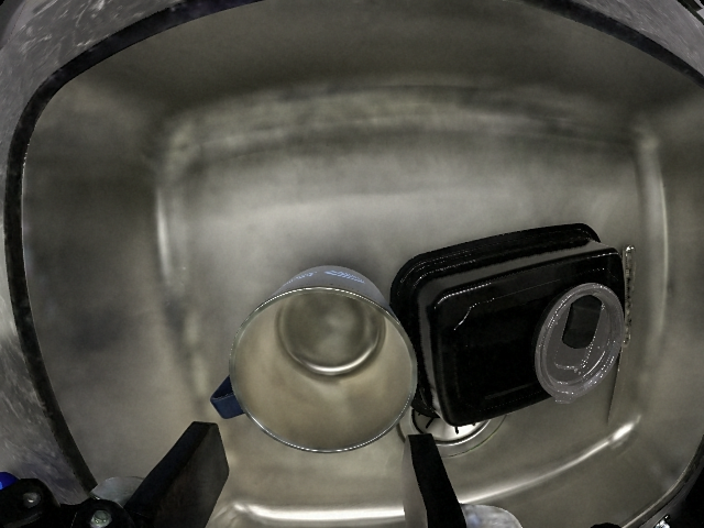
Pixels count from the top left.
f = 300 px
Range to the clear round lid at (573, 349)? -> around 7.0 inches
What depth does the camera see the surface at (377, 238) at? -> around 8.9 inches
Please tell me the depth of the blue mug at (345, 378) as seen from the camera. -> around 8.3 inches
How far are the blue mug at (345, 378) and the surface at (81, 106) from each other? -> around 10.3 inches
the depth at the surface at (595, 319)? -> around 6.6 inches
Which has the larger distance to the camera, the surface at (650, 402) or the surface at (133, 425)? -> the surface at (650, 402)
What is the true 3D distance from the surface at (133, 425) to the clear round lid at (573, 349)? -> around 13.1 inches
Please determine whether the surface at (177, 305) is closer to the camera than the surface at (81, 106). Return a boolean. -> false
